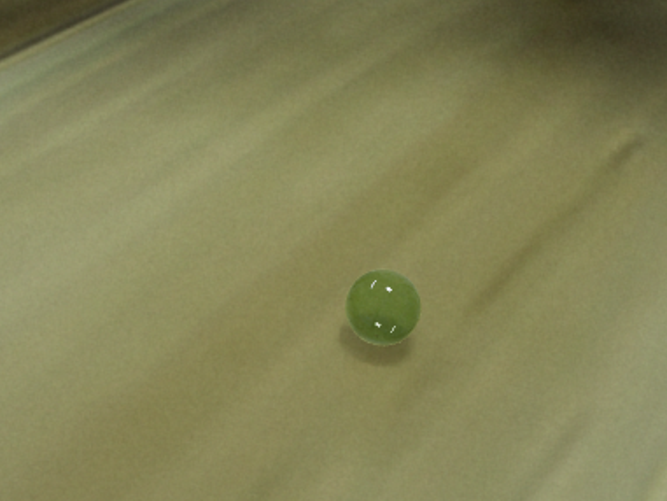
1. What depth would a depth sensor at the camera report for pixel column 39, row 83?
29 centimeters or so.
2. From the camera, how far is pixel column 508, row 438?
Close to 22 centimeters.
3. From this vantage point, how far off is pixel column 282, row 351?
Roughly 23 centimeters.
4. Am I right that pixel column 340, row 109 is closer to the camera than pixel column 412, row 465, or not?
no
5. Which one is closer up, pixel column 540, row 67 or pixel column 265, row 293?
I'd say pixel column 265, row 293.
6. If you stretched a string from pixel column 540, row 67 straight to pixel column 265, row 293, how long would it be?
Just about 13 centimeters.
